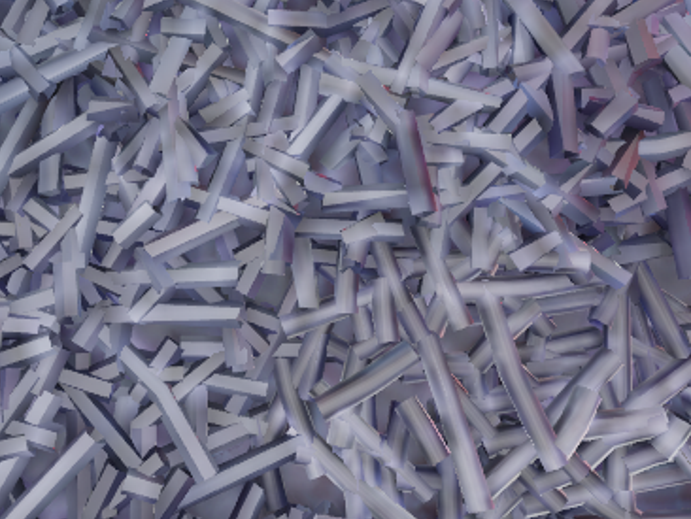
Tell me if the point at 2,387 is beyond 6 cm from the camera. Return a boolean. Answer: true
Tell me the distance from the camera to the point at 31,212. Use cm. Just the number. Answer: 8.1
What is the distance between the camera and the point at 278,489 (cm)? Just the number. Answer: 8.9
